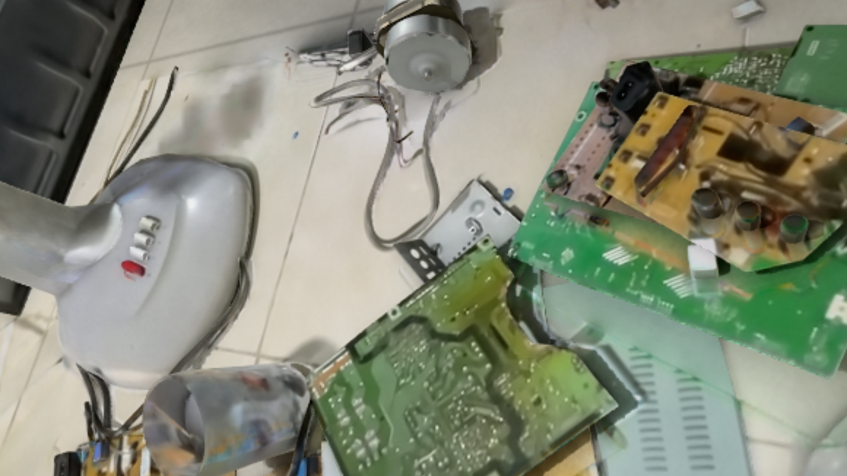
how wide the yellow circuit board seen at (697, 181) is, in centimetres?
About 9.5 centimetres, judging by the image.

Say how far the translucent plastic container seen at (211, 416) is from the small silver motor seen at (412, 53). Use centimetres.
Estimated: 39.6 centimetres.

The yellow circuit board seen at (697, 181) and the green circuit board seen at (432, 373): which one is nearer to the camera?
The yellow circuit board is closer.

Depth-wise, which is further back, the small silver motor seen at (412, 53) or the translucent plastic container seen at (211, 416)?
The small silver motor, it's more distant.

